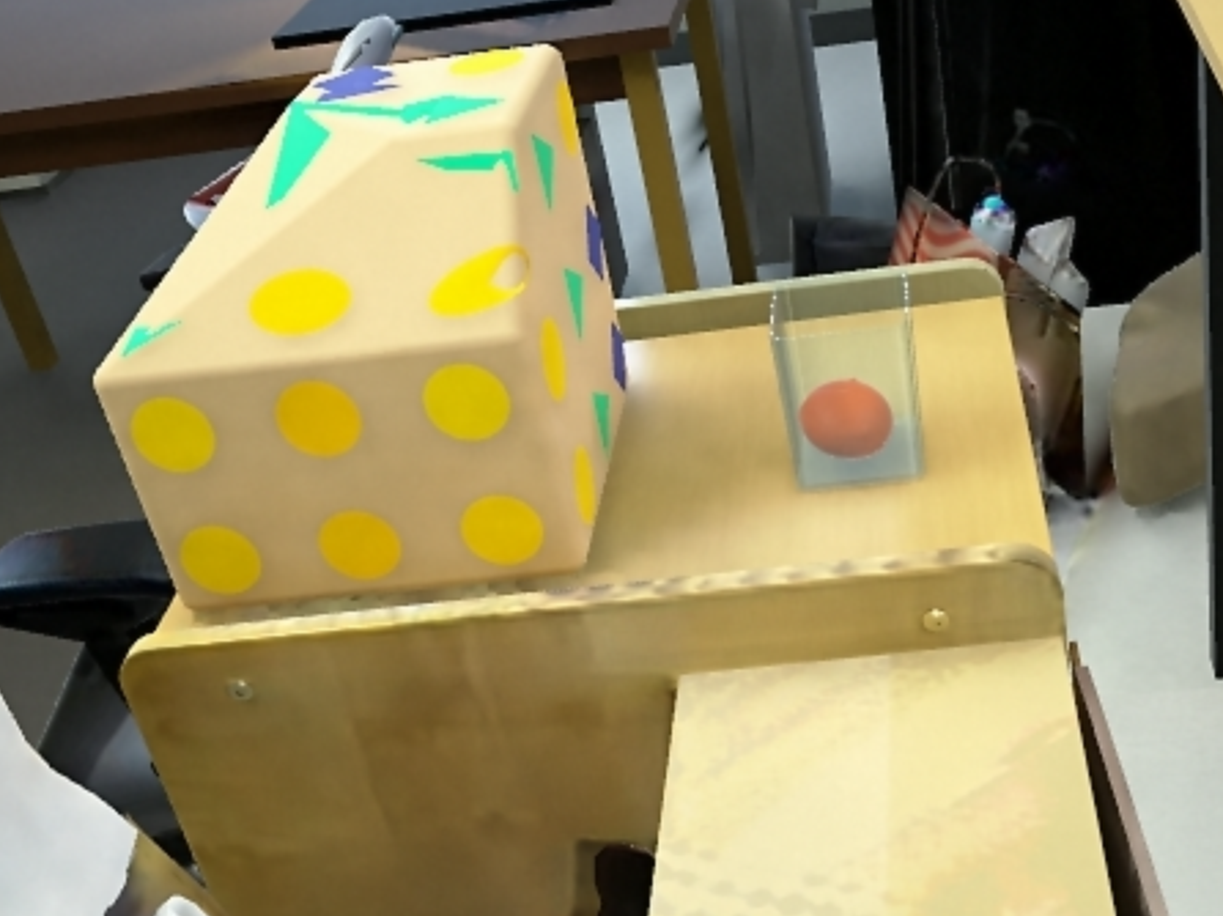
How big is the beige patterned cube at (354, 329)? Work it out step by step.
Real size ~ 23.4 cm
Endpoints: (322, 74), (387, 592)
Size in the image = sqrt((387 - 322)**2 + (592 - 74)**2) = 522 px
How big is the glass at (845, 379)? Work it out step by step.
Real size ~ 9.6 cm
Endpoints: (836, 274), (856, 487)
Size in the image = sqrt((856 - 836)**2 + (487 - 274)**2) = 214 px
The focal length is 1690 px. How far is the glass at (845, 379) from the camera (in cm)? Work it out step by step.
Depth = focal length * real size / size in the image = 1690 * 9.6 / 214 = 75.8 cm
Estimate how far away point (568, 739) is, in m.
0.701
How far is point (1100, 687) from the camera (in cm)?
216.8
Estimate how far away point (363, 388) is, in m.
0.669
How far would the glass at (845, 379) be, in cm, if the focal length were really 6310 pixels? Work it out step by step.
Depth = focal length * real size / size in the image = 6310 * 9.6 / 214 = 283.1 cm
